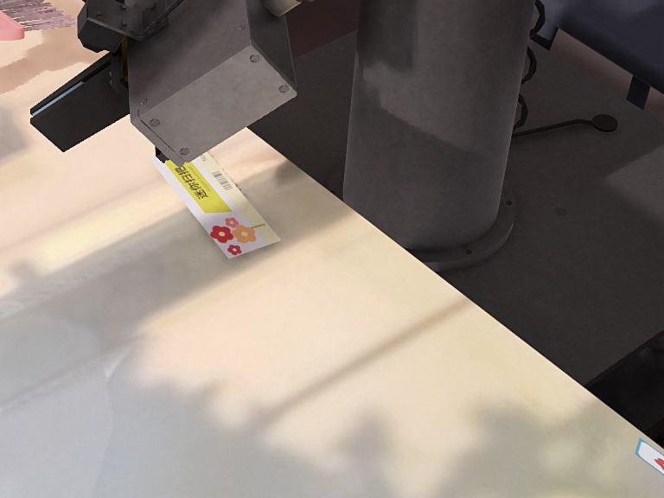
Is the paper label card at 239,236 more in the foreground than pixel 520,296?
Yes.
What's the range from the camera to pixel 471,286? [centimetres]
154 cm.
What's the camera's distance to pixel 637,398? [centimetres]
167 cm.
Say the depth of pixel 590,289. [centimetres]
155 cm.
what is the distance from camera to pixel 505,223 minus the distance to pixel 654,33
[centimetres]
-25 cm.
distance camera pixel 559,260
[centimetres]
158 cm.
